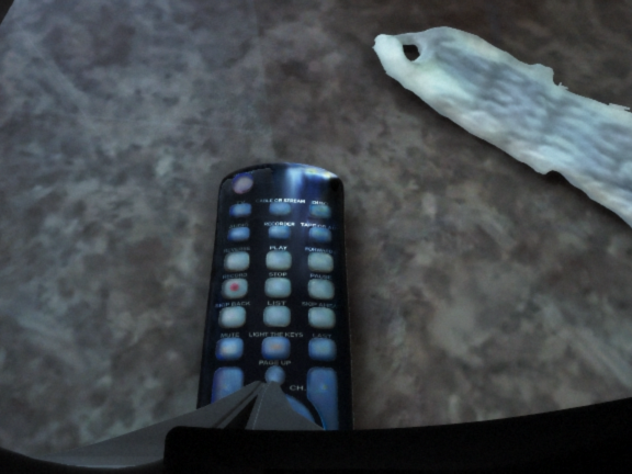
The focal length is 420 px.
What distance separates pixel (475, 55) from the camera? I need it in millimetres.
200
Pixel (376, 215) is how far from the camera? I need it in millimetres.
177
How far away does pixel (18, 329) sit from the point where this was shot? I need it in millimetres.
156
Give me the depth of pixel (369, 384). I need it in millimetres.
150
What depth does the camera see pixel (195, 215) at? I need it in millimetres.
176
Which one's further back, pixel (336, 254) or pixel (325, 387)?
pixel (336, 254)
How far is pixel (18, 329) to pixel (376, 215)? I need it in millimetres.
146
